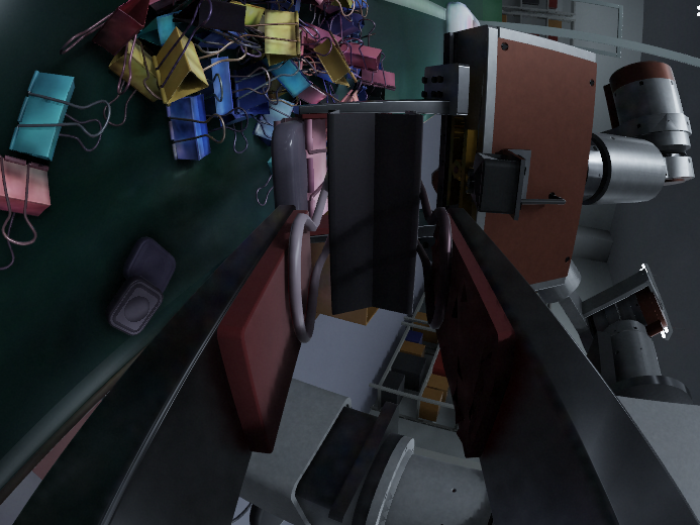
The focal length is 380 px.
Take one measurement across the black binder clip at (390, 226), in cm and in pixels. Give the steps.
Physical span ≈ 2.5 cm
Edge pixels: (291, 226), (450, 226)
Span in pixels = 450 - 291 = 159 px
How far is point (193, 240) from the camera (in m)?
0.331
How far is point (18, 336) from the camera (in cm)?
17.1
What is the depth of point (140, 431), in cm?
2.2
